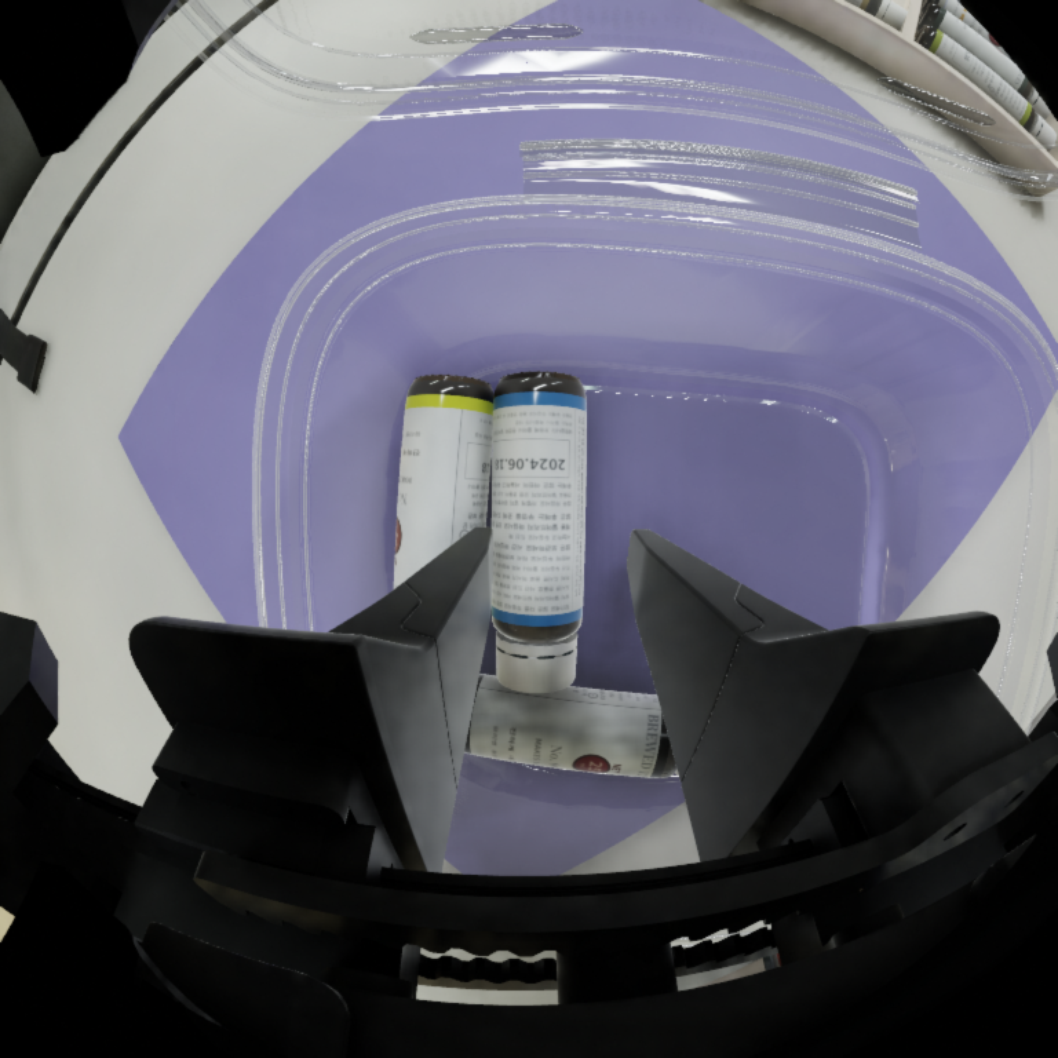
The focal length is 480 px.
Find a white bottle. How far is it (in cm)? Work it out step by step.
Position in the image: (557, 442)
Opposite edges: (539, 370), (539, 643)
Span in the image = 643 − 370 = 273 px
Actual span ≈ 6.5 cm
Depth = focal length × actual span / span in the image = 480 × 6.5 / 273 = 11.4 cm
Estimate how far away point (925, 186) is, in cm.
10.5
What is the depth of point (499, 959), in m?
0.16
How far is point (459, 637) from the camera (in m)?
0.07
